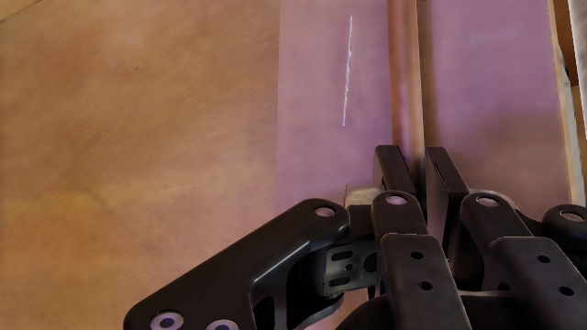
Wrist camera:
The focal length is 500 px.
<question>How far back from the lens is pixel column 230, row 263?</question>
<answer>10.0 cm</answer>
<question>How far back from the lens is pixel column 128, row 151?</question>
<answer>38.0 cm</answer>
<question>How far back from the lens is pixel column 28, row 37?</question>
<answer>52.1 cm</answer>
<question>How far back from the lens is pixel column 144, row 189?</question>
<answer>36.0 cm</answer>
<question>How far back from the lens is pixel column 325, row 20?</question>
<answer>23.5 cm</answer>
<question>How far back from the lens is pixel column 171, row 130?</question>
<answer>35.6 cm</answer>
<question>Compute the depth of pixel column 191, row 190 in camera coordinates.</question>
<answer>33.2 cm</answer>
